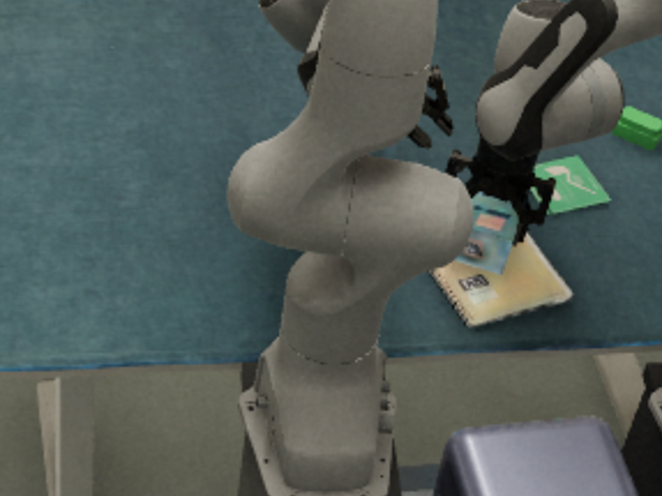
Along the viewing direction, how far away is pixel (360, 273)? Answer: 1.80m
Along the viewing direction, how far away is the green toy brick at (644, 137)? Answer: 2.43m
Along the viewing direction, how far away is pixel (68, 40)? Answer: 2.47m
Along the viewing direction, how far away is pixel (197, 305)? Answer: 2.15m
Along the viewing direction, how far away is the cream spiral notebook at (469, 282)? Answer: 2.21m
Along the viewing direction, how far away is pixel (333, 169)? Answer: 1.71m
